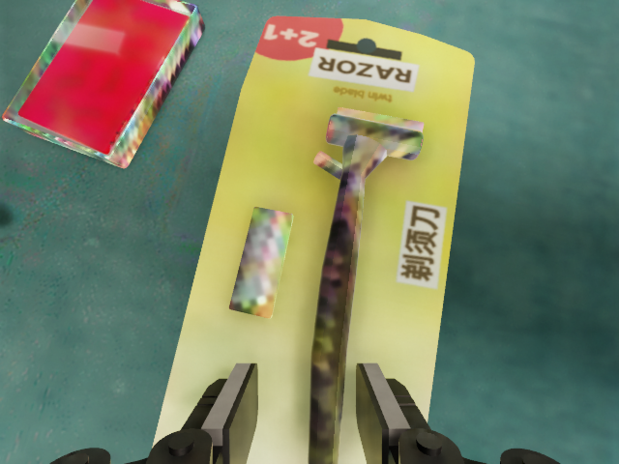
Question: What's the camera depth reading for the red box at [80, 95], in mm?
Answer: approx. 206 mm

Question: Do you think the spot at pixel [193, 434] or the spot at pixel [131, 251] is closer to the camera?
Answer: the spot at pixel [193, 434]

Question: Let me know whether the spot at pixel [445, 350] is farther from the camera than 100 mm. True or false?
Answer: true

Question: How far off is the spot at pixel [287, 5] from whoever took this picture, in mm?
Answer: approx. 239 mm

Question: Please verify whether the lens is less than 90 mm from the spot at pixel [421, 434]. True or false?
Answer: true

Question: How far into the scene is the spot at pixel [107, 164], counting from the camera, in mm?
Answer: approx. 216 mm

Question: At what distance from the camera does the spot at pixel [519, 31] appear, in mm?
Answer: approx. 236 mm

